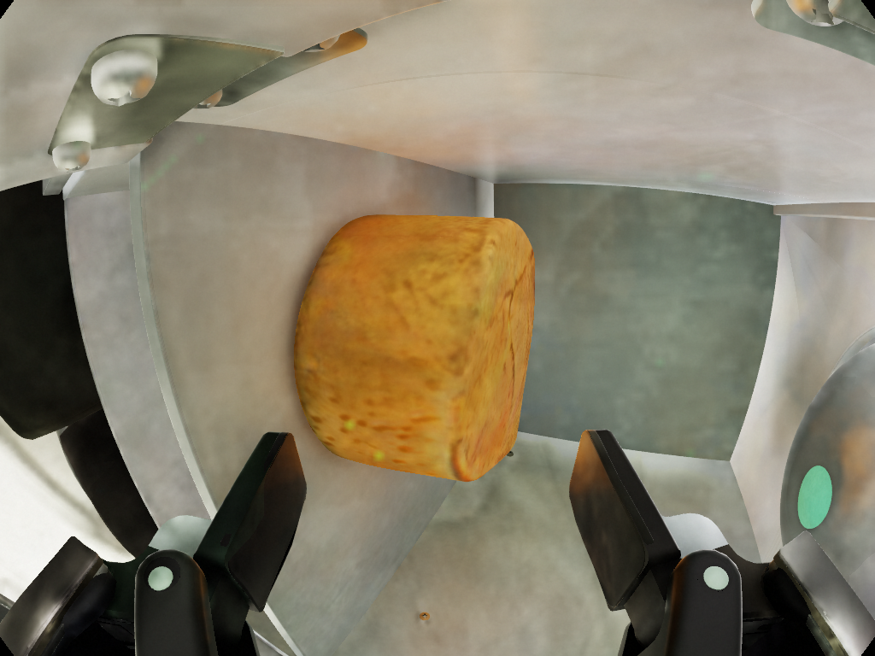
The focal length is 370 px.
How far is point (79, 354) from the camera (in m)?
0.148
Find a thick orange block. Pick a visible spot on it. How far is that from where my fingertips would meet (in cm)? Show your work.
Where the fingertips would meet: pixel (437, 451), depth ~ 8.8 cm
Thick orange block: pixel (374, 328), depth ~ 10.4 cm
Forward = object depth - fingertip depth = 10.4 - 8.8 = 1.6 cm
Right of the fingertips ~ -1.8 cm
Down from the fingertips ~ -3.0 cm
Total distance = sqrt(forward**2 + right**2 + down**2) = sqrt(1.6**2 + (-1.8)**2 + (-3.0)**2) = 3.8 cm
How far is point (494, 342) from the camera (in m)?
0.123
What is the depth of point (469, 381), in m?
0.104
